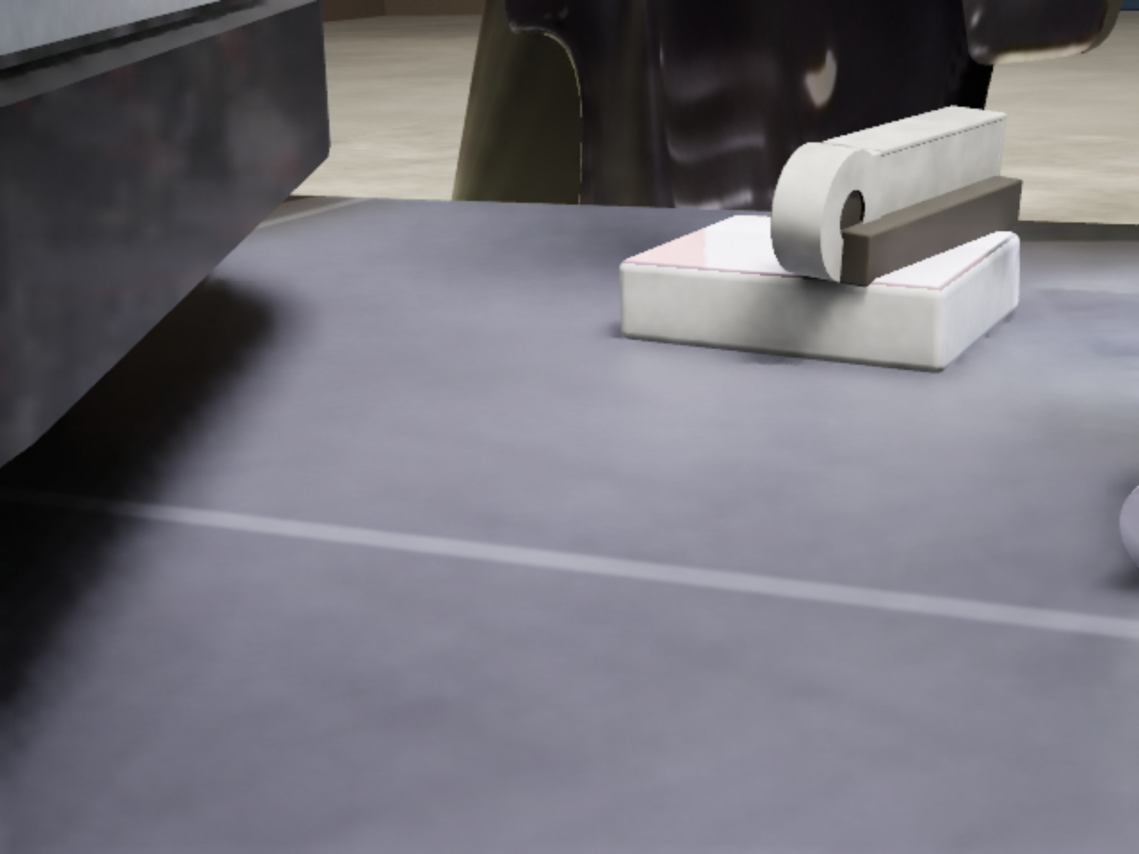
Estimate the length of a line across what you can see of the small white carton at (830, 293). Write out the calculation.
Actual span ≈ 10.7 cm
Endpoints: (619, 280), (1017, 305)
Span in the image = √((1017 - 619)² + (305 - 280)²) = 399 px
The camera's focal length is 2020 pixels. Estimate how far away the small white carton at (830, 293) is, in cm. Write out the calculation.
Depth = focal length × actual span / span in the image = 2020 × 10.7 / 399 = 54.2 cm
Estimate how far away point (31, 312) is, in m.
0.24
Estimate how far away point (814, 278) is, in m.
0.50
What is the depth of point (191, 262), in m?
0.34
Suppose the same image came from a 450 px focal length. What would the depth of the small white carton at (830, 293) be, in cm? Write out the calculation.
Depth = focal length × actual span / span in the image = 450 × 10.7 / 399 = 12.1 cm
